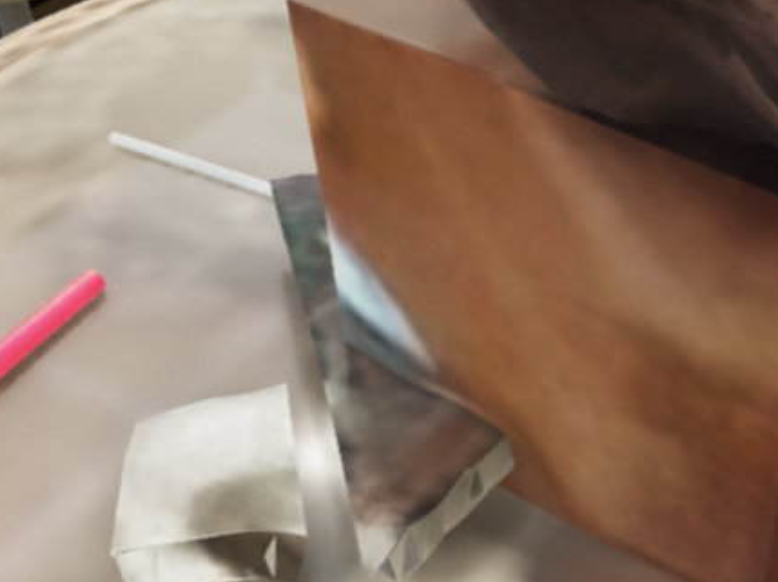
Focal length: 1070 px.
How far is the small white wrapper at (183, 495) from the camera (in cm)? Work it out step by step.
True size ≈ 4.2 cm
Edges: (117, 504), (298, 482)
Apparent size = √((298 − 117)² + (504 − 482)²) = 182 px
Depth = focal length × true size / apparent size = 1070 × 4.2 / 182 = 24.7 cm
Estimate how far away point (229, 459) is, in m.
0.26
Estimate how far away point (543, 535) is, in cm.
26.9
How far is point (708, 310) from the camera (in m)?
0.20
